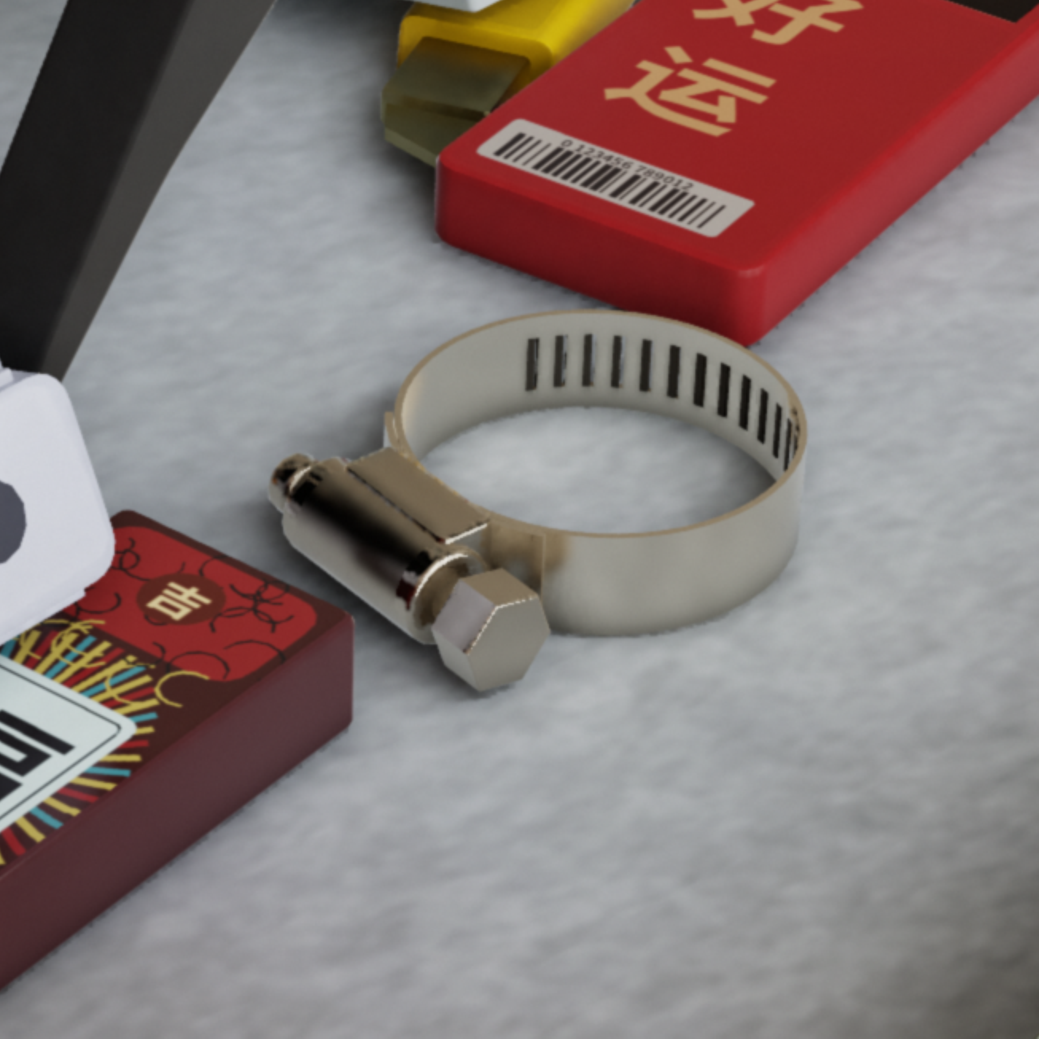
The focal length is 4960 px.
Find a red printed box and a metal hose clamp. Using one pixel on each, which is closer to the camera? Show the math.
Red printed box: pixel (802, 142), depth: about 44.9 cm
Metal hose clamp: pixel (481, 567), depth: about 39.4 cm
Depths: 39.4 < 44.9
Answer: metal hose clamp
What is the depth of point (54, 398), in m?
0.366
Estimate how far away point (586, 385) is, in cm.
42.5
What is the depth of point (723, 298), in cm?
43.2
